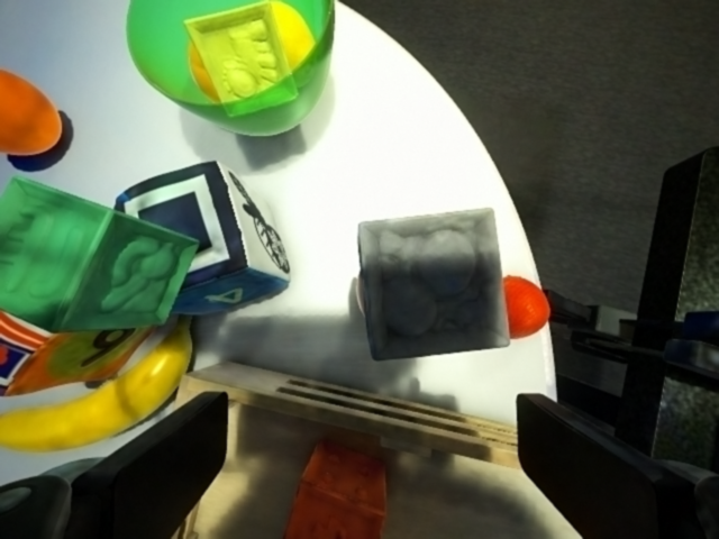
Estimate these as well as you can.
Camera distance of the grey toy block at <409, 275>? 0.105 m
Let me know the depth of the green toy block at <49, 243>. 0.112 m
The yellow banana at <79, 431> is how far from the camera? 0.191 m
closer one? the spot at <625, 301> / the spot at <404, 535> the spot at <404, 535>
